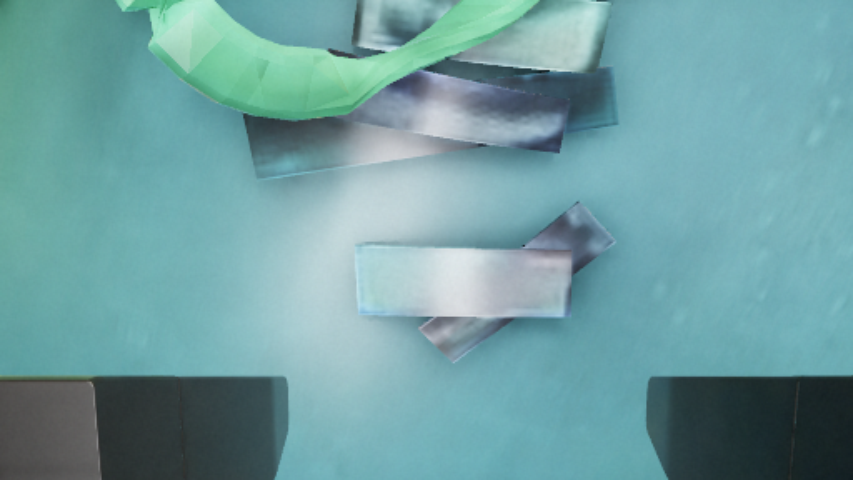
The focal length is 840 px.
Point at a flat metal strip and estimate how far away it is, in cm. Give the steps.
Location: (572, 230)
Edge pixels: (551, 223), (584, 264)
Apparent size = √((584 - 551)² + (264 - 223)²) = 53 px
Physical size ≈ 1.4 cm
Depth = focal length · physical size / apparent size = 840 · 1.4 / 53 = 22.2 cm
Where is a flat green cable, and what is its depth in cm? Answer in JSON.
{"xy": [325, 85], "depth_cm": 16.5}
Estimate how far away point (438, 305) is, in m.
0.221
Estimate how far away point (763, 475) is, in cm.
11.3
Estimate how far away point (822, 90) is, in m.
0.210
